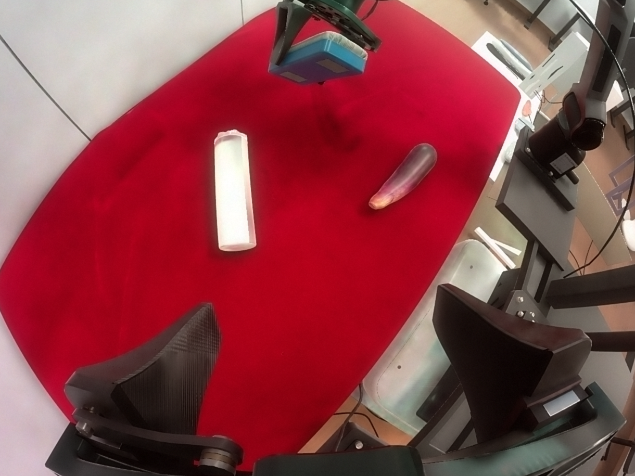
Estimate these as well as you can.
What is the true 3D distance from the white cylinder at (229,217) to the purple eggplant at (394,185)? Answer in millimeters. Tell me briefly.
Estimated: 230 mm.

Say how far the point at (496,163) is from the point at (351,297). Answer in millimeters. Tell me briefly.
Best guess: 993 mm.

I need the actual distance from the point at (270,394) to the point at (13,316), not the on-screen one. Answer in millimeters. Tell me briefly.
Looks like 492 mm.

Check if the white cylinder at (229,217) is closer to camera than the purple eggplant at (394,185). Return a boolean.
True

